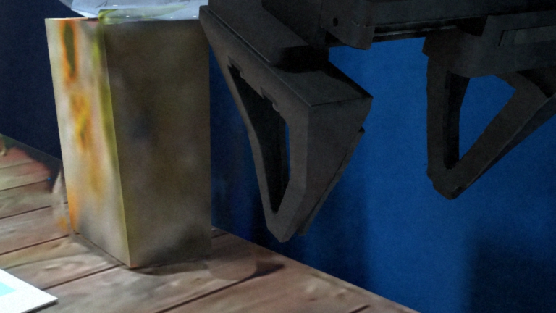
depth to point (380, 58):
0.424 metres.
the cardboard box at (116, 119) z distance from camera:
0.416 metres.
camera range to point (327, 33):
0.214 metres.
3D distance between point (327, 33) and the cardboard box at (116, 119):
0.228 metres.
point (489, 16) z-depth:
0.210 metres.
